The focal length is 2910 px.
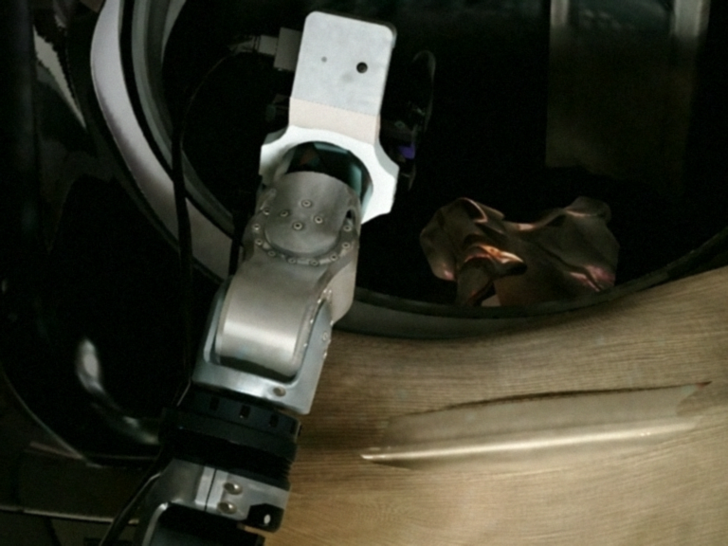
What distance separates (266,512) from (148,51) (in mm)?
514

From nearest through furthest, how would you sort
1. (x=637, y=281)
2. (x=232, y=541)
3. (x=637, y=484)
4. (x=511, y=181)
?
(x=232, y=541)
(x=637, y=484)
(x=637, y=281)
(x=511, y=181)

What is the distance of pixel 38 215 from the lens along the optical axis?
1.637 meters

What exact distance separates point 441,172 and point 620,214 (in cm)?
14.7

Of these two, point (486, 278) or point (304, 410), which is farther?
point (486, 278)

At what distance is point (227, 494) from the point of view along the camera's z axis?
1.376 m

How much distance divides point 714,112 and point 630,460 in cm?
63.5

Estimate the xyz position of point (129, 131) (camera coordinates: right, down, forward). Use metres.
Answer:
(-0.143, -0.086, 1.771)

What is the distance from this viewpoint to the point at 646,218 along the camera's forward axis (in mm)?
2210

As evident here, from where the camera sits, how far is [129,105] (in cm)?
178.3

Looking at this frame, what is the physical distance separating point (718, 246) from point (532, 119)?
596 mm

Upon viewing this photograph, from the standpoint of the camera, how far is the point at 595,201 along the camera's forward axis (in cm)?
217.0

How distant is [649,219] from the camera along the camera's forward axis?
7.252ft

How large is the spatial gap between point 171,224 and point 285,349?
1.186ft

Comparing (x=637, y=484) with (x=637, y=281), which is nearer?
(x=637, y=484)

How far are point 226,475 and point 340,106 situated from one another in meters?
0.208

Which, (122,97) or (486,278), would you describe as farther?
(486,278)

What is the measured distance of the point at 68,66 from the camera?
1768 mm

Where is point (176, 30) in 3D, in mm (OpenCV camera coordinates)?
(-130, -169, 2025)

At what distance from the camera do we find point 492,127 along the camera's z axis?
2.322 metres

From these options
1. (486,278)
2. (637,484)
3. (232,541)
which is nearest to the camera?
(232,541)

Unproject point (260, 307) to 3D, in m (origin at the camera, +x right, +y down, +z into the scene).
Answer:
(-0.050, 0.017, 1.388)

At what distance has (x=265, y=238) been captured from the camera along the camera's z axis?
1429 millimetres
